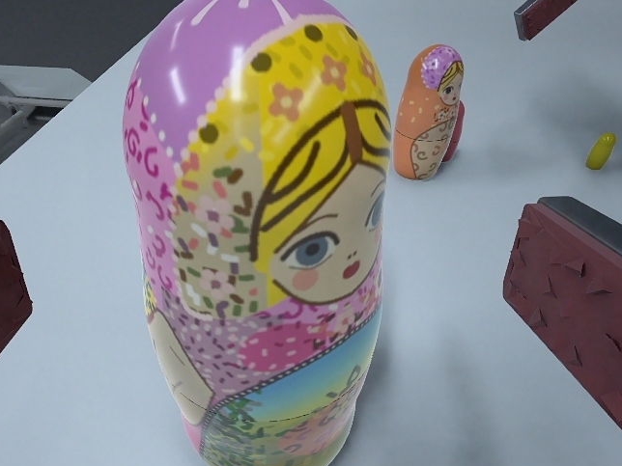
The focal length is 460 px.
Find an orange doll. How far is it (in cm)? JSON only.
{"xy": [438, 108], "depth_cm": 31.1}
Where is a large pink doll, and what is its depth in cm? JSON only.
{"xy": [239, 227], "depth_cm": 9.5}
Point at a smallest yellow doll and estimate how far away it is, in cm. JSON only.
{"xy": [597, 153], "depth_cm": 35.3}
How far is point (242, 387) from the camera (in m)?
0.13
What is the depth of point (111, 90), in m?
0.49
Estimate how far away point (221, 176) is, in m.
0.09
